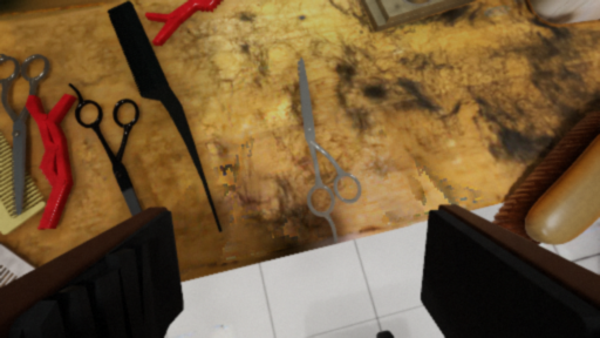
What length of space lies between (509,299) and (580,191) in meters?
0.209

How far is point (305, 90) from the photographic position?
232mm

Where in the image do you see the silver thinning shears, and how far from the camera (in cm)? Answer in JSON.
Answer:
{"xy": [306, 100], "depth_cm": 22.9}

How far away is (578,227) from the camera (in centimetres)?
17.3

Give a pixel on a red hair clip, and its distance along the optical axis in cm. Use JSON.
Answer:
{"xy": [63, 180], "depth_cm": 20.7}

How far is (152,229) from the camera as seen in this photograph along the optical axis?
0.054m

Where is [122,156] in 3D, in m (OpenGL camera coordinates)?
(-0.150, 0.010, -0.220)

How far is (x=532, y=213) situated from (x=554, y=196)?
1.7 centimetres

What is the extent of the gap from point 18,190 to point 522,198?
39.7 centimetres

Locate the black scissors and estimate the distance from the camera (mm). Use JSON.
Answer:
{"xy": [115, 161], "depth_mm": 216}

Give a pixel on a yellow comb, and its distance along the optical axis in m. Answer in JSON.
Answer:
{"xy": [6, 222], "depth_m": 0.205}

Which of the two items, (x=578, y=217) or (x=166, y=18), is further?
(x=166, y=18)

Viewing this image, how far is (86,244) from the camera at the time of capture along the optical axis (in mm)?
45

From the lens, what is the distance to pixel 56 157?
212 mm

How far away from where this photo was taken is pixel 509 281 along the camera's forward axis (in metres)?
0.039

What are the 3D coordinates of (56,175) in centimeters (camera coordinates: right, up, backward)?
(-19.6, -0.5, -20.9)

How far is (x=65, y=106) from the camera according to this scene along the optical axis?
0.734 feet

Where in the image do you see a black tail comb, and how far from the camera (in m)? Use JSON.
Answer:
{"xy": [152, 71], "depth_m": 0.235}

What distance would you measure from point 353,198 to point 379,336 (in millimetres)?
985

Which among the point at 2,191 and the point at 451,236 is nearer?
the point at 451,236

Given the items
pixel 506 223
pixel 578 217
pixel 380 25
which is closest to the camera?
pixel 578 217

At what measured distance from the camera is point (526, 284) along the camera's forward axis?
0.118 feet
